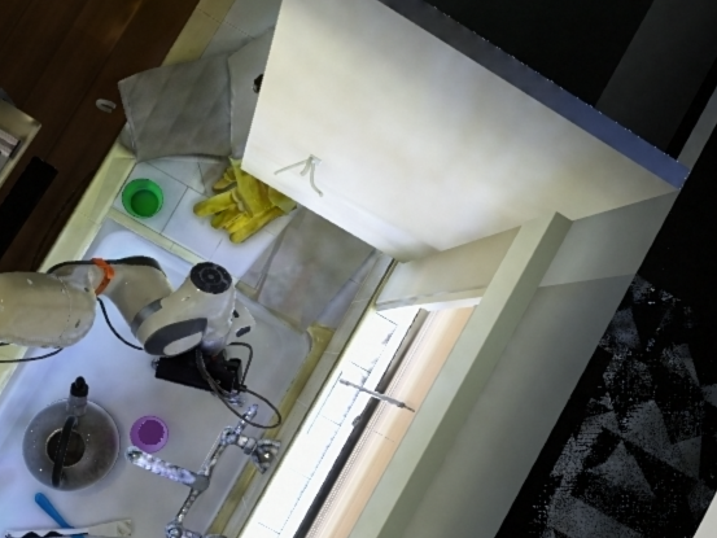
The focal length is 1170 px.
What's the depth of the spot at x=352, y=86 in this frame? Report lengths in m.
1.13 m
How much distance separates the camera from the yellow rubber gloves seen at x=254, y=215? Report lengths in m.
2.35 m
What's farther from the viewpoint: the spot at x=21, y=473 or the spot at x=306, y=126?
the spot at x=21, y=473
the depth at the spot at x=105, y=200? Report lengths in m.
2.35 m
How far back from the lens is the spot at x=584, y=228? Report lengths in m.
1.10 m
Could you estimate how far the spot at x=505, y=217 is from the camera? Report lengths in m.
1.30 m
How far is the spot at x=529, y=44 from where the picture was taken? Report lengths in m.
1.28 m
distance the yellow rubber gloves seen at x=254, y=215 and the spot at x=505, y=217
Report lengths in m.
1.11 m
